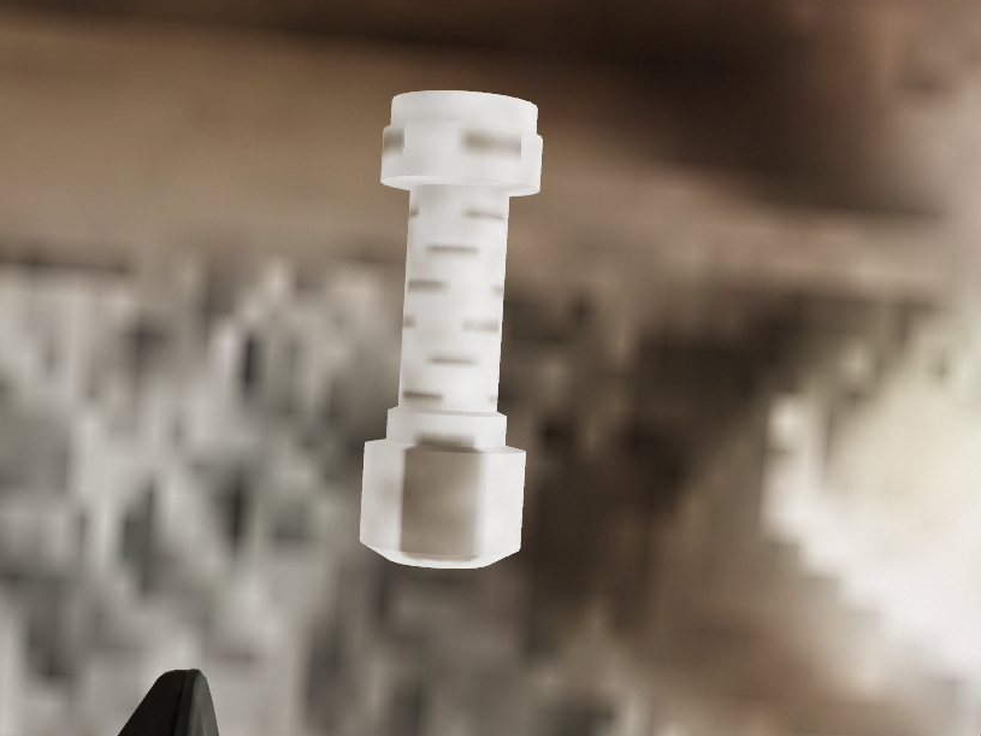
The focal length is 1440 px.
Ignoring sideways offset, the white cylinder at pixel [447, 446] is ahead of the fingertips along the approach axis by five centimetres.
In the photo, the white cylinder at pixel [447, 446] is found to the left of the gripper.
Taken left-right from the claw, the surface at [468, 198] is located one centimetre to the left.
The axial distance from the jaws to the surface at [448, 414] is five centimetres.
